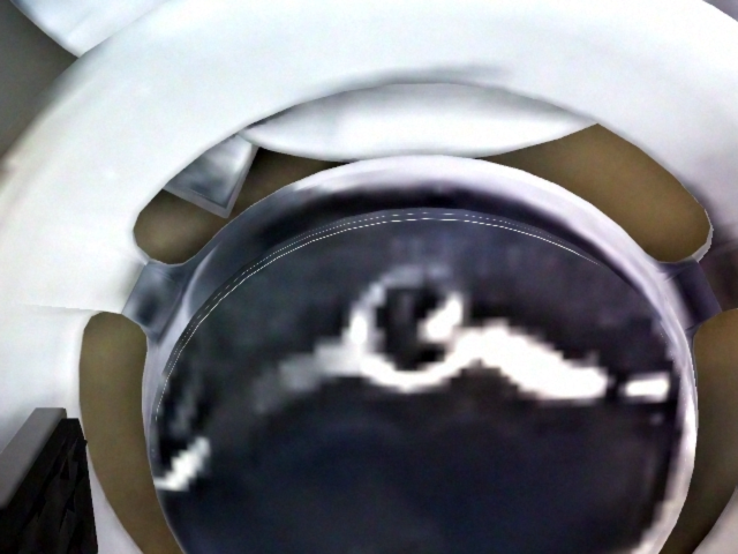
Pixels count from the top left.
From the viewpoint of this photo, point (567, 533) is 12 centimeters away.
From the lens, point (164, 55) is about 10 centimeters away.
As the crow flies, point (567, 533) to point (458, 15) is 7 centimeters.
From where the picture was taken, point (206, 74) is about 10 centimeters away.
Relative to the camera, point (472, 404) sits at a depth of 11 centimeters.
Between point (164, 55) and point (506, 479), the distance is 7 centimeters.
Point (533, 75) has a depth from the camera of 11 centimeters.
